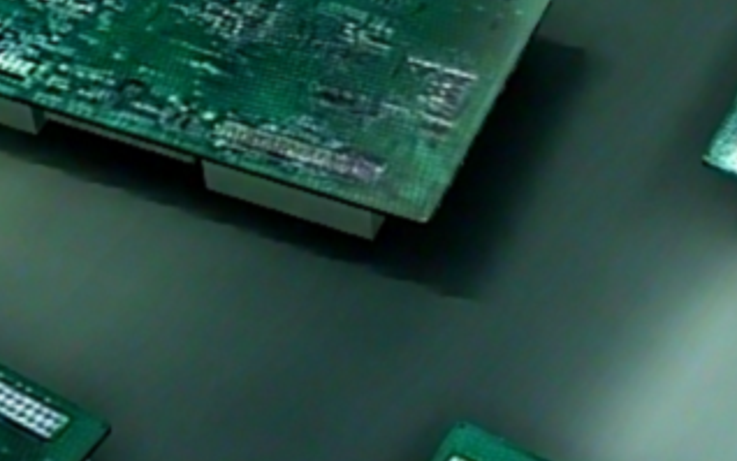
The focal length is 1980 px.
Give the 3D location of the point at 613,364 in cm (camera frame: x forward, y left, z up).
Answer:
(44.2, -5.5, -3.0)

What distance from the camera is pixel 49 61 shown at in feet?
1.59

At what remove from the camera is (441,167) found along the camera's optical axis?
1.500ft

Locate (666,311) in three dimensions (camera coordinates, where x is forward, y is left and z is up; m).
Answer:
(0.451, -0.068, -0.019)

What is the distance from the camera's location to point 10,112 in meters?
0.49

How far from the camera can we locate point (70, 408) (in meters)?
0.42

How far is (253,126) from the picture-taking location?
18.44 inches

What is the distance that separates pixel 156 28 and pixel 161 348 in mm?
87

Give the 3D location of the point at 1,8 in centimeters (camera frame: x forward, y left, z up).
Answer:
(49.8, 9.2, 5.6)

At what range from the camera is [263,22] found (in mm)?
491

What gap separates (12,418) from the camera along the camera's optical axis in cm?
41.8

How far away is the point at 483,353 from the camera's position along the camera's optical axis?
446 millimetres

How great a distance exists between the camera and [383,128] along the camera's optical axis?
46.6 centimetres

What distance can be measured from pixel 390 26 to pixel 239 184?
55 millimetres
